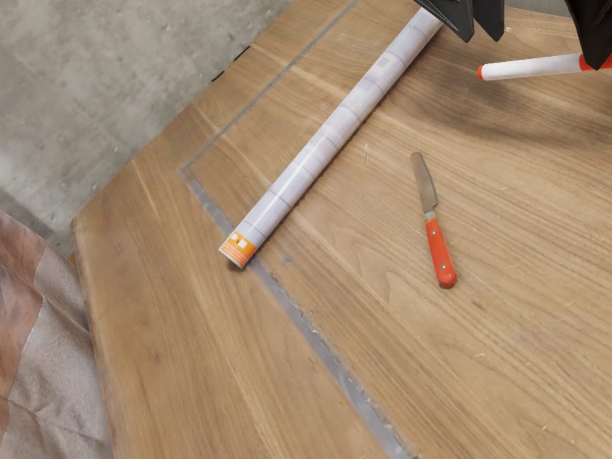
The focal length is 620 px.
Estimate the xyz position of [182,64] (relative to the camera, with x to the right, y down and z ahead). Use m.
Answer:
(-0.251, -0.336, 1.260)

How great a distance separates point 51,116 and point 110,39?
18.7 centimetres

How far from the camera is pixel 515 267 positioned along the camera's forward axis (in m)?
0.55

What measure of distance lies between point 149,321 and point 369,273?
0.36 m

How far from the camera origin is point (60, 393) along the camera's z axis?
2.633ft

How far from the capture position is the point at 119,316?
0.93 m

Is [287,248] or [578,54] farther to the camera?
[287,248]

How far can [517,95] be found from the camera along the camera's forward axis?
2.248 ft

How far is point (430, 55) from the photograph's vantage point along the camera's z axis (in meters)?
0.84

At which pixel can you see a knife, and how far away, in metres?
(423, 180), 0.692 metres

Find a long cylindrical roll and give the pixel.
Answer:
(241, 238)

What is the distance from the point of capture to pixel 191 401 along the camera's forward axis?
28.02 inches

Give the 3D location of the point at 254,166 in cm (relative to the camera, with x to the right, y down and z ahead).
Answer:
(-7.9, -9.8, 95.6)

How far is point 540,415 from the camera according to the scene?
458mm

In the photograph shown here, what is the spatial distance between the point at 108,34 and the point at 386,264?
815mm

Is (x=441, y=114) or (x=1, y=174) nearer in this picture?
(x=441, y=114)

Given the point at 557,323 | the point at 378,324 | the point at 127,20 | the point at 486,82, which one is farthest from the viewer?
the point at 127,20

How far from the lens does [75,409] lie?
2.629ft

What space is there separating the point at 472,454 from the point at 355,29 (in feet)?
2.48
